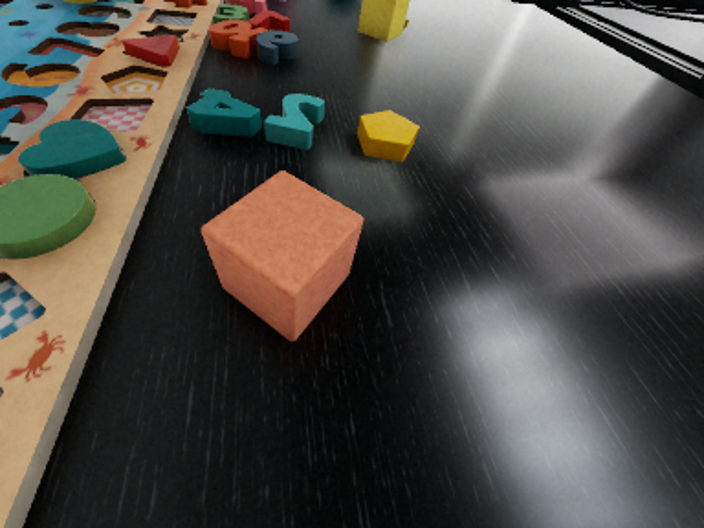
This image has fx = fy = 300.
Quick check: the orange cube located at (277,272) wider than 8 centimeters?
(A) No
(B) Yes
A
Which is closer: the yellow cube located at (380,8), the orange cube located at (277,272)?
(A) the yellow cube
(B) the orange cube
B
